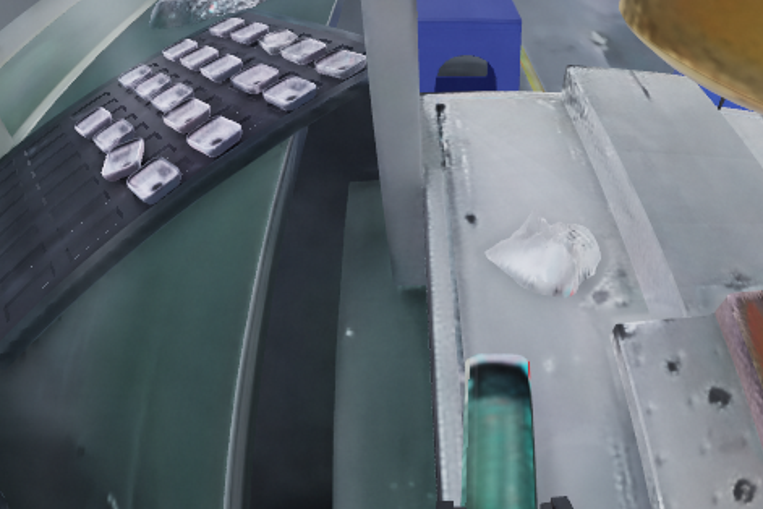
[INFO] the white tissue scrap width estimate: 4.5 centimeters
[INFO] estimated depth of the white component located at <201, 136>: 33.0 centimeters
